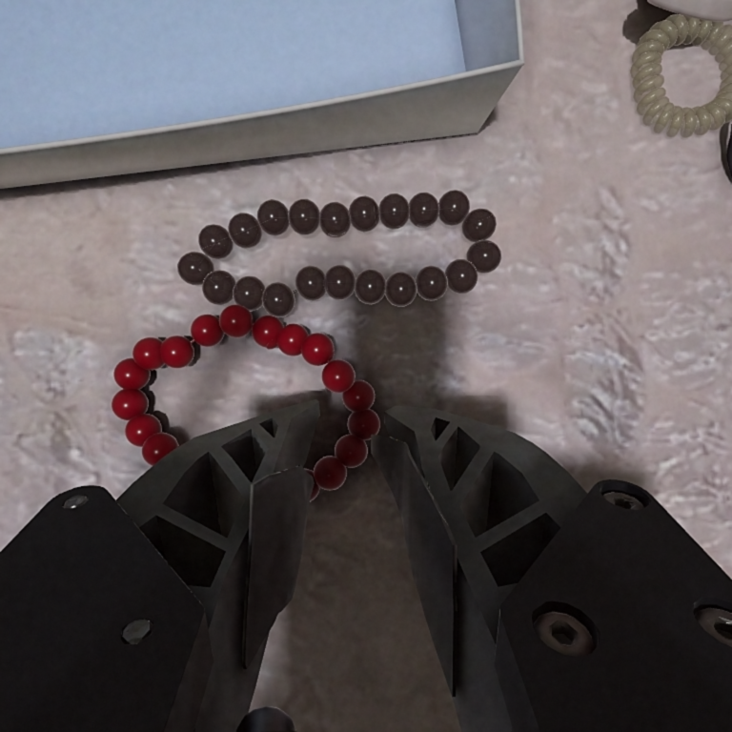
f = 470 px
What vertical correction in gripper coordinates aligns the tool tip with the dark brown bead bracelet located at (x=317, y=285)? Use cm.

The gripper's vertical error to the dark brown bead bracelet located at (x=317, y=285), expressed in its own frame, is 3.2 cm up.

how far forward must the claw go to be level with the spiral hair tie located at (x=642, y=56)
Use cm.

About 6.6 cm.

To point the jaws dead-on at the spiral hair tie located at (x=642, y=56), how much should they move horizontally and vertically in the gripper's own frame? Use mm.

To line the gripper up with the spiral hair tie located at (x=642, y=56) in its own frame, it should move 93 mm to the right and 97 mm up.

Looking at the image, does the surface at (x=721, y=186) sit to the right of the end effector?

Yep.

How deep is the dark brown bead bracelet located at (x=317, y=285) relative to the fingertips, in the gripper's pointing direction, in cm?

The dark brown bead bracelet located at (x=317, y=285): 3.0 cm.

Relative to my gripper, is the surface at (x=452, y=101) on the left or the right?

For the surface at (x=452, y=101), it's right.

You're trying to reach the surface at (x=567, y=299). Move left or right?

Right!

